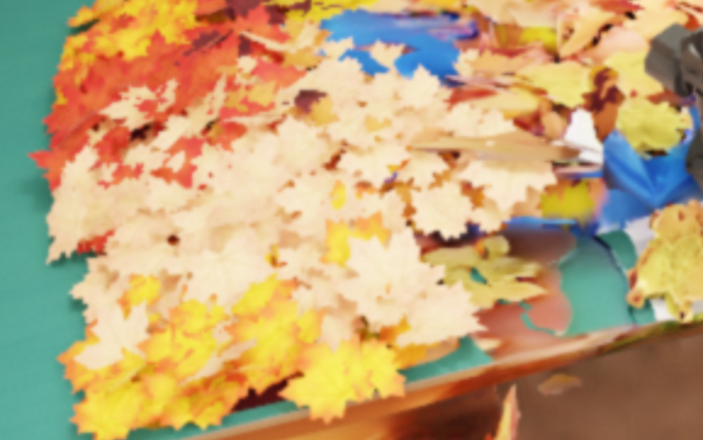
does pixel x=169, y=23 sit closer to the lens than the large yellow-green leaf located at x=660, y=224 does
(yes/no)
No
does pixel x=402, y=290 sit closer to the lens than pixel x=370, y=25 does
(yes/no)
Yes
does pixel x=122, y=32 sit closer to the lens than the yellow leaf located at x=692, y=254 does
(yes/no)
No
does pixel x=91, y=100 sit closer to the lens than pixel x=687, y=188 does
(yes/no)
No
